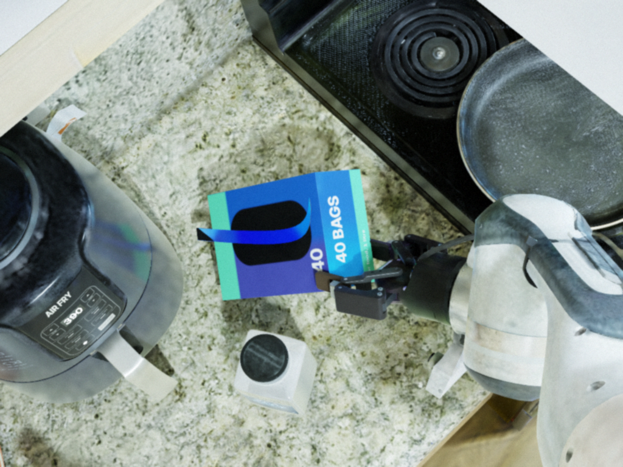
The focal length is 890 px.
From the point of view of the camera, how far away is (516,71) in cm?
118.7

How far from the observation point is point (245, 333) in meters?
1.180

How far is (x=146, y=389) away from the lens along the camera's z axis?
41.81 inches

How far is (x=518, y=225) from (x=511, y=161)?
0.421 metres

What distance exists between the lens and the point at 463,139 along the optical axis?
1.131 m

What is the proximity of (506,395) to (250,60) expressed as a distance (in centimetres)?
70.4

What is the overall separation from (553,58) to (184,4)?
672 mm

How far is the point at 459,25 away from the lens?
1227 mm

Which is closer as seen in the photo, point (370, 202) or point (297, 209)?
point (297, 209)

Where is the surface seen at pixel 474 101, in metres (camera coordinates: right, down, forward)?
(0.214, -0.173, 1.171)

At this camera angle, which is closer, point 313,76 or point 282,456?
point 282,456

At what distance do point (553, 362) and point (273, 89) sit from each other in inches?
30.50

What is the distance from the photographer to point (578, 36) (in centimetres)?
56.6

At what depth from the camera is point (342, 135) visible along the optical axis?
4.130ft

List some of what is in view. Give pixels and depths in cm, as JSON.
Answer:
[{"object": "blue box", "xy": [303, 210], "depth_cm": 102.7}, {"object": "air fryer basket", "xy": [69, 382], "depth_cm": 105.0}]

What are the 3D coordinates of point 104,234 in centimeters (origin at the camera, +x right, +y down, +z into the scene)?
(-21.7, 0.1, 93.8)

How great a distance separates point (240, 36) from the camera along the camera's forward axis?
1.318 meters

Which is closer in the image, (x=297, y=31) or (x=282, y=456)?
(x=282, y=456)
